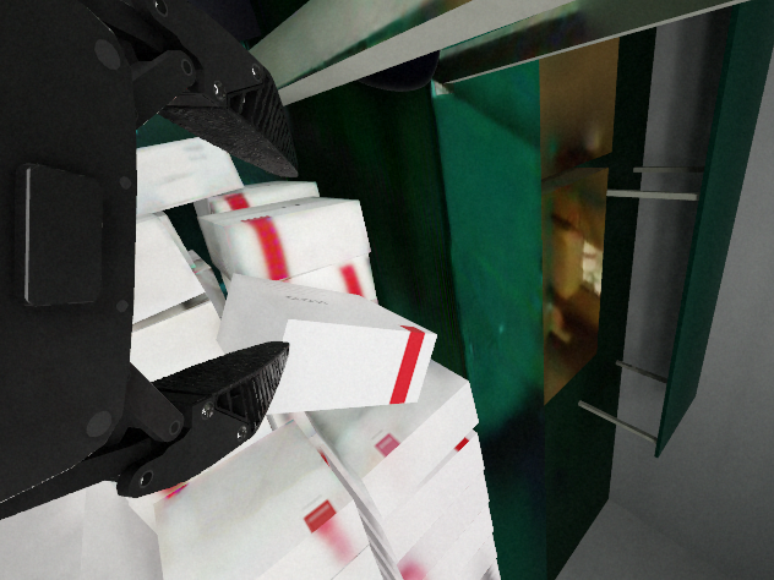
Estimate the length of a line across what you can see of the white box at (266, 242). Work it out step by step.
True size ≈ 16.8 cm
Edge pixels: (209, 253), (364, 225)
Apparent size = sqrt((364 - 209)^2 + (253 - 225)^2) = 158 px
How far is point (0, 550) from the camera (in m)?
0.221
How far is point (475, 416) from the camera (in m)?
0.379
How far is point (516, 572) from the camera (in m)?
1.615
